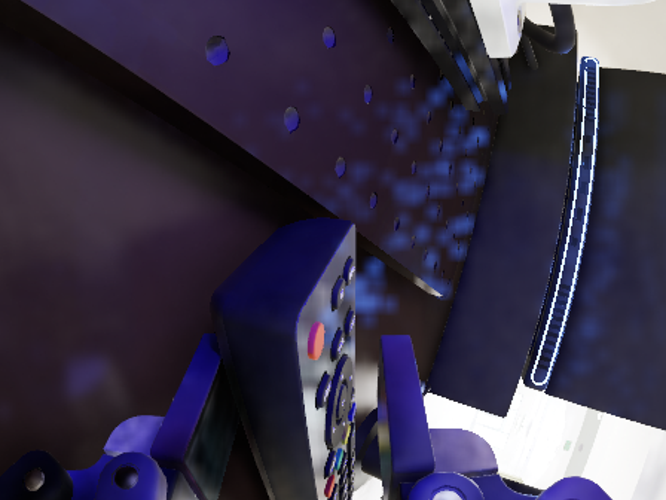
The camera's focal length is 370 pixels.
Input: Please tell me the depth of the spot at pixel (153, 344) as seen from the camera. (Unit: centimetres)
Output: 7.4
Input: Please tell me the depth of the spot at pixel (323, 164) as seen from the camera. (Unit: centimetres)
Output: 9.3
Input: Please tell me the depth of the remote control at (299, 360) as seen from the camera. (Unit: centimetres)
Output: 6.3
Input: Please tell me the depth of the spot at pixel (131, 231) as seen from the camera. (Unit: centimetres)
Output: 6.5
Input: Please tell me the depth of the spot at pixel (341, 204) as seen from the camera. (Unit: centimetres)
Output: 10.5
Input: Please tell me the depth of the spot at pixel (265, 334) as seen from the camera. (Unit: centimetres)
Output: 6.1
